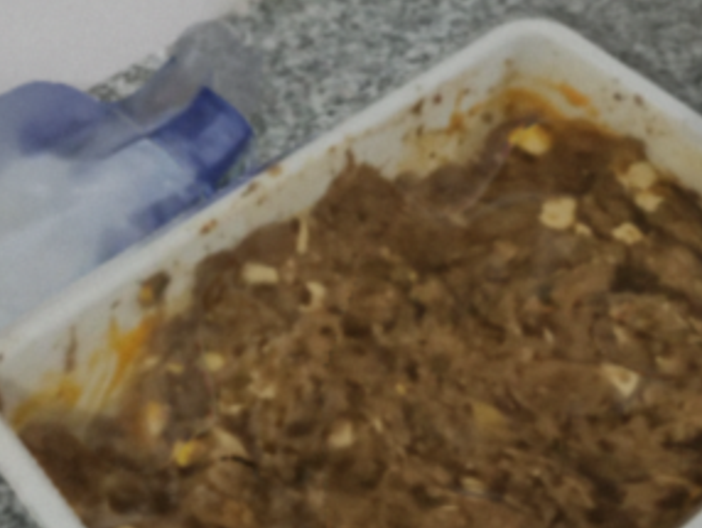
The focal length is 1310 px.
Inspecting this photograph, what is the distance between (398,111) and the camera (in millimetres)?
728

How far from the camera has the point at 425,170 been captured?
775 millimetres

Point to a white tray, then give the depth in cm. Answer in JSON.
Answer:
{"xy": [141, 335], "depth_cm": 68.1}

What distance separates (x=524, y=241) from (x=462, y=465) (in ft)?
0.42

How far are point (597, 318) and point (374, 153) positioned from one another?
5.92 inches

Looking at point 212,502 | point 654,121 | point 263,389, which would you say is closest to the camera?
point 212,502

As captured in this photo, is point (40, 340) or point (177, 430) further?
point (177, 430)

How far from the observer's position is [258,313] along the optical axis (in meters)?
0.69

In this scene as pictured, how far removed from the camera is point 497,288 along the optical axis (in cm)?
71.8

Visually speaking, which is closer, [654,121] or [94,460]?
[94,460]

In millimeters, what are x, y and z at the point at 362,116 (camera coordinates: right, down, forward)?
(6, -80, 715)

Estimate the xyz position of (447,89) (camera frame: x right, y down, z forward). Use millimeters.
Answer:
(54, -98, 748)

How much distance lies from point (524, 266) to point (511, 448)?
0.10 m

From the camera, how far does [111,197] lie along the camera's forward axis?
744 millimetres

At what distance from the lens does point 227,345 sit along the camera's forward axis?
69.3cm

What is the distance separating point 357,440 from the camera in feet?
2.12

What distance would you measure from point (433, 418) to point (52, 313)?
0.649 ft

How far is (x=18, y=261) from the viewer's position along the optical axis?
2.381 ft
